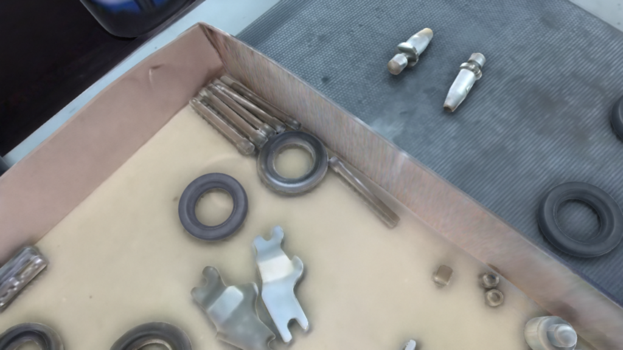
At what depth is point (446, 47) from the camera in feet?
0.98

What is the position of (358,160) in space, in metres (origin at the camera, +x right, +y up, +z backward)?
(0.029, 0.009, -0.255)

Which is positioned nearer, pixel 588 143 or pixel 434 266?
pixel 434 266

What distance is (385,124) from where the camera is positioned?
280mm

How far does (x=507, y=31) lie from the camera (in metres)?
0.30

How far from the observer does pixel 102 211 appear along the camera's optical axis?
0.27 m

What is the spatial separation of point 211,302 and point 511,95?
0.24m

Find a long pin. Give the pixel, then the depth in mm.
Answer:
[246,149], 271 mm

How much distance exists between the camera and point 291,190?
25.8 centimetres

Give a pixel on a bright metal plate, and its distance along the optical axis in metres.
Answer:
[281, 285], 0.237 metres

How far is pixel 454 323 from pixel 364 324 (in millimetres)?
49

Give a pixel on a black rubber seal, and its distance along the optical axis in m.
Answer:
(546, 206), 0.240 m

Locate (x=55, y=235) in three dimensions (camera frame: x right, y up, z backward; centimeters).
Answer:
(-16.8, -4.0, -27.0)

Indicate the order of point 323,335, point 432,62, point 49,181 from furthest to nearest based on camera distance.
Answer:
1. point 432,62
2. point 49,181
3. point 323,335

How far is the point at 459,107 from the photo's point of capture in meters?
0.28

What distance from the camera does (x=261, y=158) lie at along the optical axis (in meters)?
0.27

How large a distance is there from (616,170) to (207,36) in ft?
0.89

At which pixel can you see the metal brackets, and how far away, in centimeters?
(238,325), 23.1 centimeters

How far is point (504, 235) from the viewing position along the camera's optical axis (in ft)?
0.66

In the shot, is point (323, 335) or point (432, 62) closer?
point (323, 335)

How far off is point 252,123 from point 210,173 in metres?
0.04

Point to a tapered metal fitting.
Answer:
[419, 44]
